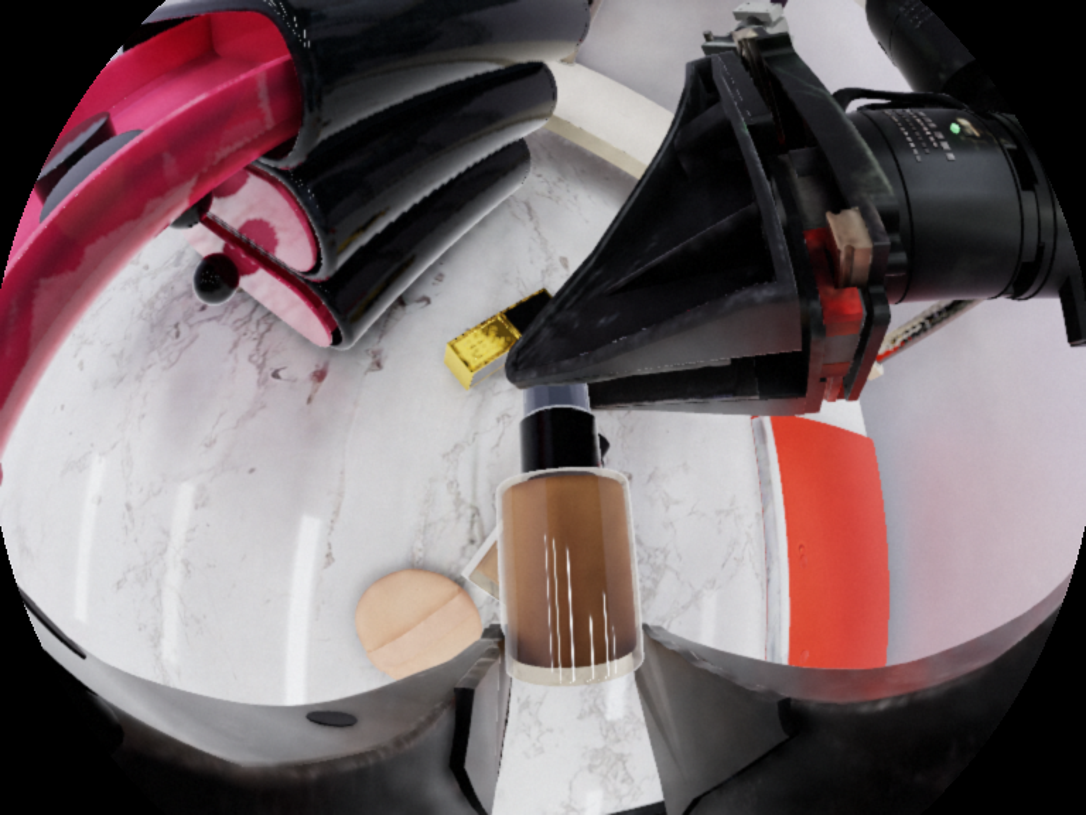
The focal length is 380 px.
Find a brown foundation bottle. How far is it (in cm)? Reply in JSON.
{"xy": [559, 604], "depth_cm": 7.6}
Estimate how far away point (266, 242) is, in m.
0.13
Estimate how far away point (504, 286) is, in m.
0.25
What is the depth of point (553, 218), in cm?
29.3
